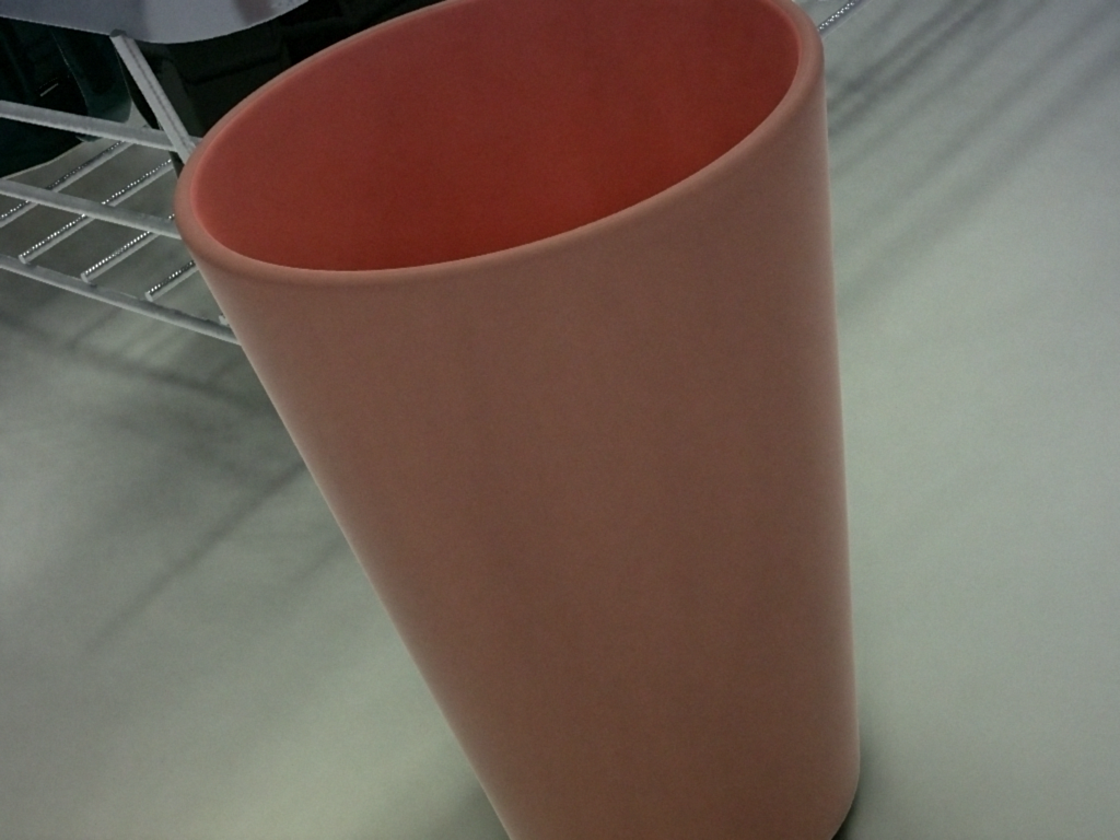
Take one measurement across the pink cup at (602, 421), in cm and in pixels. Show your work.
Real size ≈ 7.4 cm
Opposite edges: (292, 437), (842, 409)
Size in the image = sqrt((842 - 292)^2 + (437 - 409)^2) = 551 px
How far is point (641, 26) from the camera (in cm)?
27.6
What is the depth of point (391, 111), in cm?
28.3
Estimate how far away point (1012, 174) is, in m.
0.459
